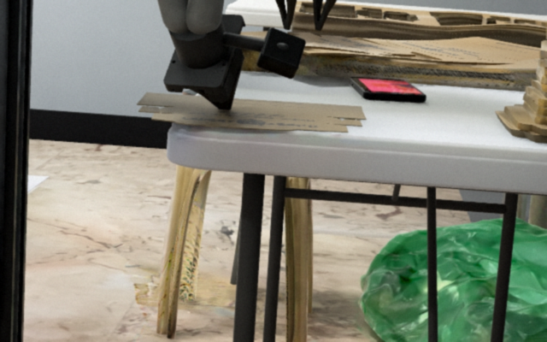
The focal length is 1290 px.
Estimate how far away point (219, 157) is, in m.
1.35
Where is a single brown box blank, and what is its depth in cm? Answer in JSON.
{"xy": [292, 110], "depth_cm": 148.8}
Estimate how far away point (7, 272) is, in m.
1.86
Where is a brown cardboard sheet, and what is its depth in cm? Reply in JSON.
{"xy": [475, 50], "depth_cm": 205.1}
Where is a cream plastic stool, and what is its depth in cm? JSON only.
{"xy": [184, 228], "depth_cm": 296.2}
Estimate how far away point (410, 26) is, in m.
2.24
